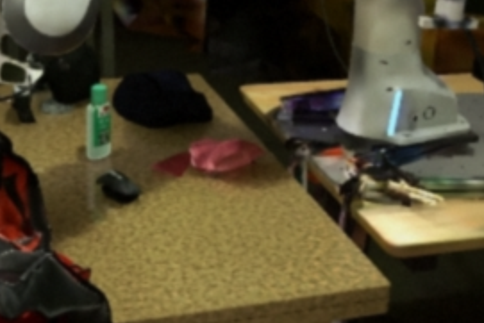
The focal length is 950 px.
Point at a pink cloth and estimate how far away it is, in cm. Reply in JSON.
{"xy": [215, 150], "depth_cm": 145.5}
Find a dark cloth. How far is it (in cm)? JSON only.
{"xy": [156, 107], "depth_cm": 161.5}
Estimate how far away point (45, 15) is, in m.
1.014
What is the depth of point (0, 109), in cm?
165.6
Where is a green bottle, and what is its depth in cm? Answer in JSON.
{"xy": [95, 143], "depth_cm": 146.0}
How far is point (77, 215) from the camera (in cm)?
129.2
